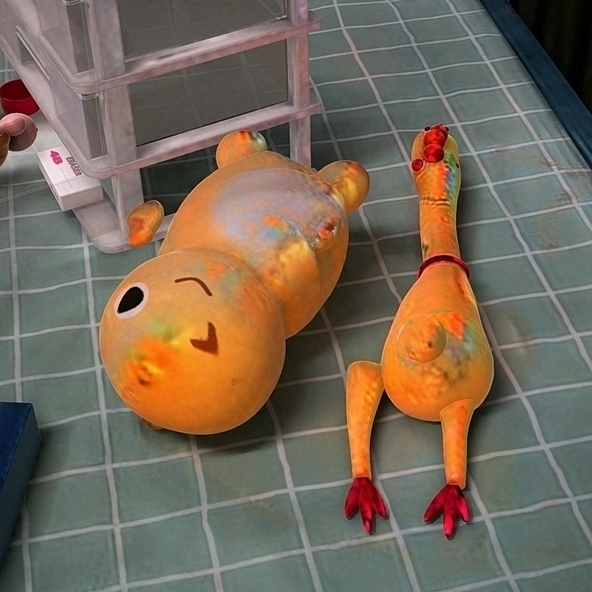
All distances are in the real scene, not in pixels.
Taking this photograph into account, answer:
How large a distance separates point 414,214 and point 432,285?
0.13 metres

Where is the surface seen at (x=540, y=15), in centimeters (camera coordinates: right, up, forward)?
(24.2, 27.8, 118.9)

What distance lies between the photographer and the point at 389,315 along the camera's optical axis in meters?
0.74

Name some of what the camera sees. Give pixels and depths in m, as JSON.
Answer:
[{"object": "orange rubber chicken", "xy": [446, 348], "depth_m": 0.648}, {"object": "plush toy", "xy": [166, 346], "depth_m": 0.608}]

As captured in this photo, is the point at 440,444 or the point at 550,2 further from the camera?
the point at 550,2

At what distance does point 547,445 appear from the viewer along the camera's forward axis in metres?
0.66

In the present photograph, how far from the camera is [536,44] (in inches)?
38.60

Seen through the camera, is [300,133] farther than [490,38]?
No

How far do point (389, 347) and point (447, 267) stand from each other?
0.268 ft

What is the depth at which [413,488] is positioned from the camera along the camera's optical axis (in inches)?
25.33

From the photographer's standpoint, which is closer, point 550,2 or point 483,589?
point 483,589

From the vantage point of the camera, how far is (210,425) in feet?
2.07

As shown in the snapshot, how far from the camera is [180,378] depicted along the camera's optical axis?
2.002ft

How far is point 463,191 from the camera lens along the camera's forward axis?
0.83 meters

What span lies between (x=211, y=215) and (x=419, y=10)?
16.96 inches

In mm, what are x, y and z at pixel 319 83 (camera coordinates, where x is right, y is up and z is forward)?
(19, 166, 939)

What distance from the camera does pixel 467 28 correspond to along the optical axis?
1.00 metres

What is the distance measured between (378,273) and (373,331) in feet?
0.18
